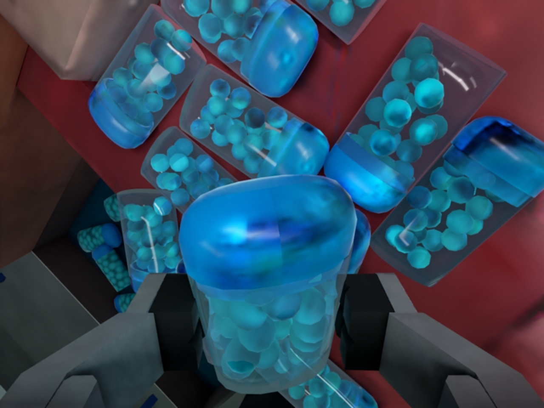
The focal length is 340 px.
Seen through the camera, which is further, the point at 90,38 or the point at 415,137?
the point at 90,38

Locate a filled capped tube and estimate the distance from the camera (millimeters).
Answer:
(265, 346), 86 millimeters

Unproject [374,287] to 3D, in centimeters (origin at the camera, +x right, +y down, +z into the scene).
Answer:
(2.5, 2.0, 8.2)

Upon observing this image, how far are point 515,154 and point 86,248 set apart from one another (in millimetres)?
524

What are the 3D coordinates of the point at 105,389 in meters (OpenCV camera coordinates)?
(-0.032, 0.036, 0.067)

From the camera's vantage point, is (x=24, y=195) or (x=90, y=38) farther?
(x=24, y=195)

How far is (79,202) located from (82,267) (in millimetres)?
108

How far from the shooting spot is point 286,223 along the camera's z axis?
0.211 ft

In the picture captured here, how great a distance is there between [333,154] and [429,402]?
3.84 inches

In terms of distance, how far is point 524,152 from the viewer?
117mm

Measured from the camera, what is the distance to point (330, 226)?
0.219 feet

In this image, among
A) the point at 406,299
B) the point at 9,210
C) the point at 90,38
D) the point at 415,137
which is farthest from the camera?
the point at 9,210

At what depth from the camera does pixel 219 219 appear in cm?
6.4

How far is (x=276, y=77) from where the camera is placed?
14.1 cm

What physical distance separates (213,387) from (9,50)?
49.8 cm

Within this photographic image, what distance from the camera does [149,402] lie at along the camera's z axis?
1.52 metres

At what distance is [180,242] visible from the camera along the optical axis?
6.9 centimetres

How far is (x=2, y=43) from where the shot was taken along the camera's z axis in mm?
197
